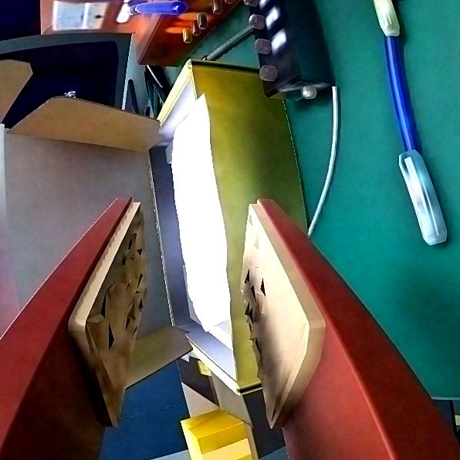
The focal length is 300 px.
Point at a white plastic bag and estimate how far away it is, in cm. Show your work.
Location: (195, 182)
Edges: (186, 117), (215, 328)
Span in pixels = √((215 - 186)² + (328 - 117)²) = 213 px
Actual span ≈ 13.8 cm
Depth = focal length × actual span / span in pixels = 300 × 13.8 / 213 = 19.4 cm
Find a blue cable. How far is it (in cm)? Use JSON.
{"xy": [423, 205], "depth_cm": 9.5}
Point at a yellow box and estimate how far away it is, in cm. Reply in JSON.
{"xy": [211, 425], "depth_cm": 87.8}
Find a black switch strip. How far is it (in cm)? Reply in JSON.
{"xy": [289, 11], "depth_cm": 12.7}
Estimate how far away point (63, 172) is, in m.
0.235
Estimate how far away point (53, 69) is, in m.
0.404
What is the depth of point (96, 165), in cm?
26.5
